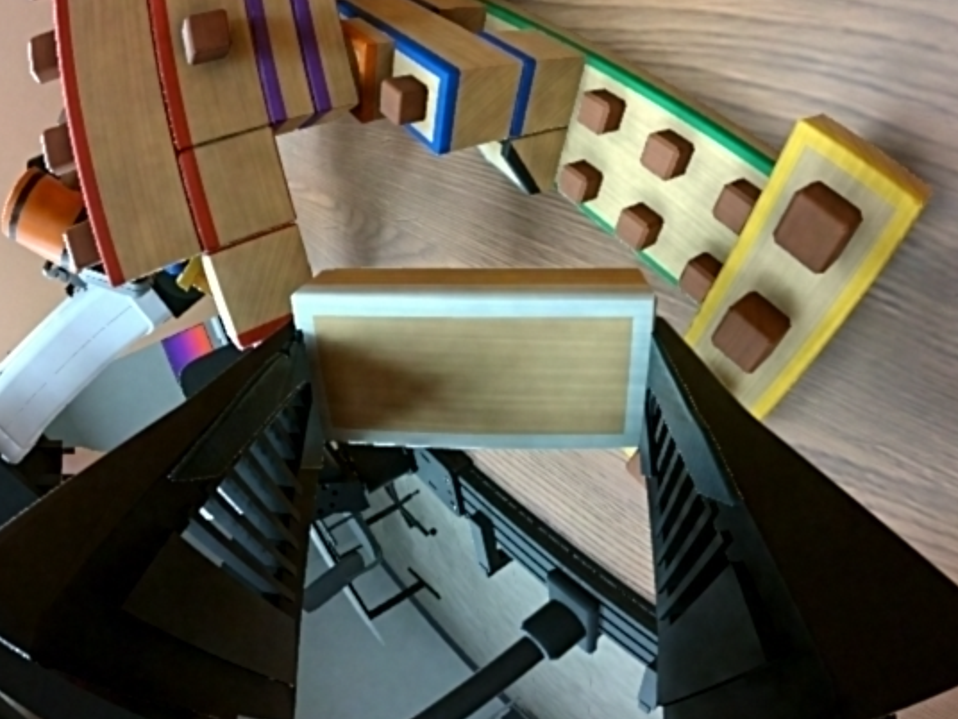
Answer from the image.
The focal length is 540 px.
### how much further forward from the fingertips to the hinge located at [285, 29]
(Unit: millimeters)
97 mm or so.

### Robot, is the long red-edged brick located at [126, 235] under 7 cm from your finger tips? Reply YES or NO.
NO

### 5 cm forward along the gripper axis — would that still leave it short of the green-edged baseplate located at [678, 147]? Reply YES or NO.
YES

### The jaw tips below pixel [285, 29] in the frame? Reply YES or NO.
YES.

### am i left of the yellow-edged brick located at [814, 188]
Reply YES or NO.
YES

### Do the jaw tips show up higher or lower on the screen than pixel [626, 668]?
In the image, the jaw tips appear higher than pixel [626, 668].

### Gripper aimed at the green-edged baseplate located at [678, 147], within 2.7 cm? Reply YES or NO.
NO

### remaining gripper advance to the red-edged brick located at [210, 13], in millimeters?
About 75 mm along the axis.

